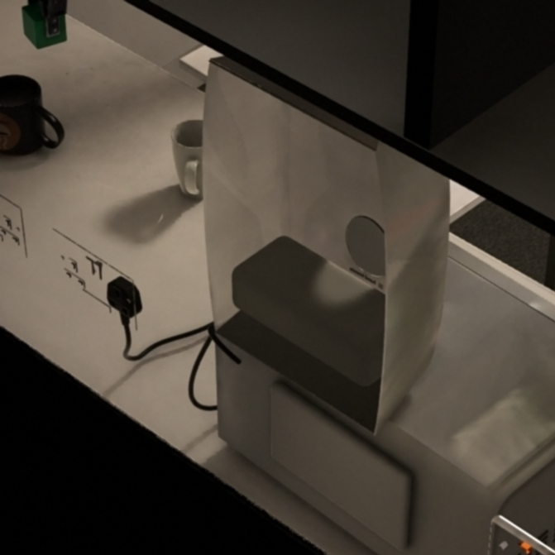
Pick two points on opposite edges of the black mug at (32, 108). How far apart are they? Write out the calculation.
Physical span ~ 11.3 cm
Edge pixels: (32, 78), (32, 153)
Apparent span = 153 - 78 = 75 px
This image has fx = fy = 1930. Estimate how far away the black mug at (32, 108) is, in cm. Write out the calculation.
Distance from the camera = focal length * physical span / apparent span = 1930 * 11.3 / 75 = 290.8 cm
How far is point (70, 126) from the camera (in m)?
2.984
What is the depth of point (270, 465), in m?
2.412
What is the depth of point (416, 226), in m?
1.999
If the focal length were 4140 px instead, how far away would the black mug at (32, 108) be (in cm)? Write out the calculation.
Distance from the camera = focal length * physical span / apparent span = 4140 * 11.3 / 75 = 623.8 cm
